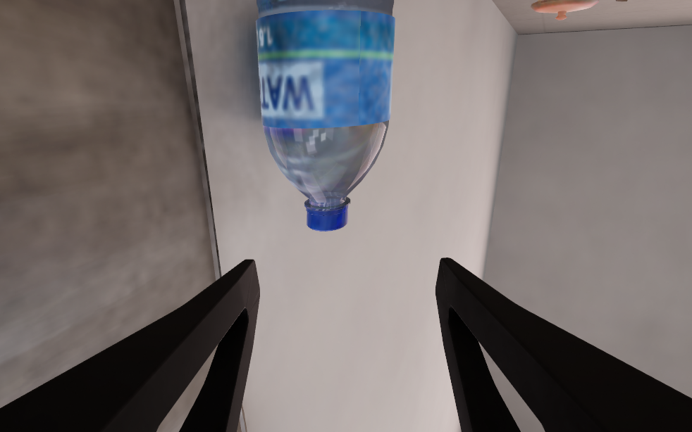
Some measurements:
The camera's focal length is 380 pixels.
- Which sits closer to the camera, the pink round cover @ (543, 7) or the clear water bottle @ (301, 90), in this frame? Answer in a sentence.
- Between the clear water bottle @ (301, 90) and the pink round cover @ (543, 7), the nearer to the camera turns out to be the clear water bottle.
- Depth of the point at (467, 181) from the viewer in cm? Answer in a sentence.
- In this image, the depth of the point at (467, 181) is roughly 114.3 cm.
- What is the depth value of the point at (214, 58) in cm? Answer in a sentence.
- The point at (214, 58) has a depth from the camera of 22.1 cm.
